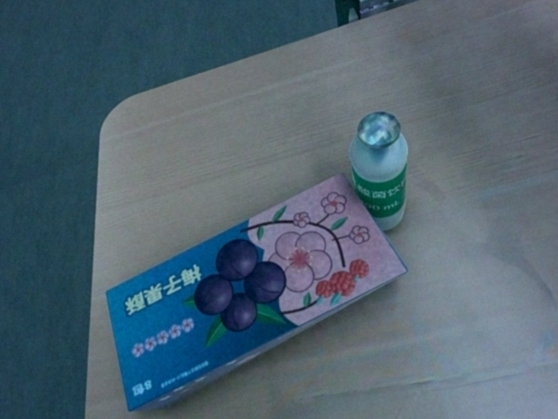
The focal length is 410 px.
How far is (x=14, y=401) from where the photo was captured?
1101mm

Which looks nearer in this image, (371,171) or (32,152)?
(371,171)

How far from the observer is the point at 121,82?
5.290 ft

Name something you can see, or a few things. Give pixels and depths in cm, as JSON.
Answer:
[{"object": "white bottle", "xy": [374, 174], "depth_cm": 26.6}]

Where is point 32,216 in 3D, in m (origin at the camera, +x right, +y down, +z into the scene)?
(-0.853, 0.025, 1.394)

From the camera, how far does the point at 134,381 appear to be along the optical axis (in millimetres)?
280

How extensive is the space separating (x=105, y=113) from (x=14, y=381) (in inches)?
37.51

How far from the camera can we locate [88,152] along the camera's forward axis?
4.836 feet

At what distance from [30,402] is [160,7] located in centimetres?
158.0

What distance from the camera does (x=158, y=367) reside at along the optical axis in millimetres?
281

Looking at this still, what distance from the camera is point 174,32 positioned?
1.677 meters

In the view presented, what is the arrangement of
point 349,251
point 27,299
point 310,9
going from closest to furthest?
point 349,251 → point 27,299 → point 310,9

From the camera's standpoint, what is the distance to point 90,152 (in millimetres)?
1472

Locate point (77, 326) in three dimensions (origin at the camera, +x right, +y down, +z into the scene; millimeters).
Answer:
(-578, 336, 1162)

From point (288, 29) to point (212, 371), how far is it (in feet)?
4.848

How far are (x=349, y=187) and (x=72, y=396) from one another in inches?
43.08

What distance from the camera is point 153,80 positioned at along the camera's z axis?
157.3 centimetres
